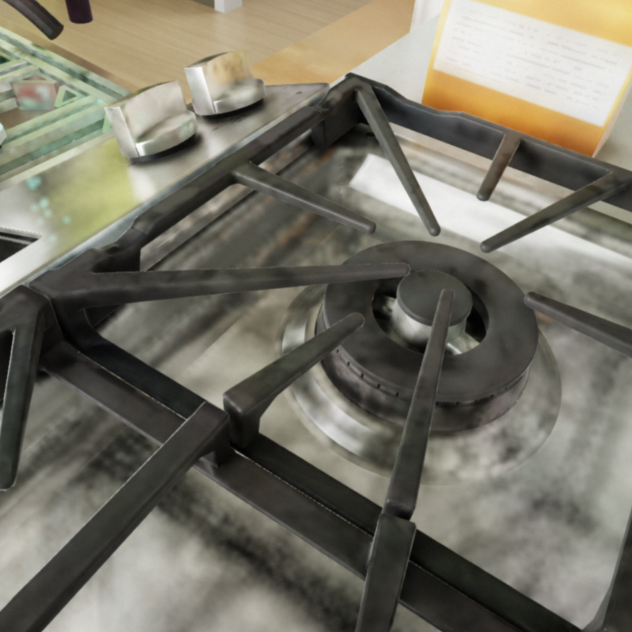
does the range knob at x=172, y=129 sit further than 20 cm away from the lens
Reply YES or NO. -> YES.
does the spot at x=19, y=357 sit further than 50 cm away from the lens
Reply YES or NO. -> NO.
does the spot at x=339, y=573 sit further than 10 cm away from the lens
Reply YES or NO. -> YES.
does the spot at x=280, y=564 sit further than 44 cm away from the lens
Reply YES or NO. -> NO.
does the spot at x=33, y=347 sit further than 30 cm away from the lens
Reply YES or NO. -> NO.
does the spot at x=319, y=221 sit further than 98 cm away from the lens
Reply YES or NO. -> NO.
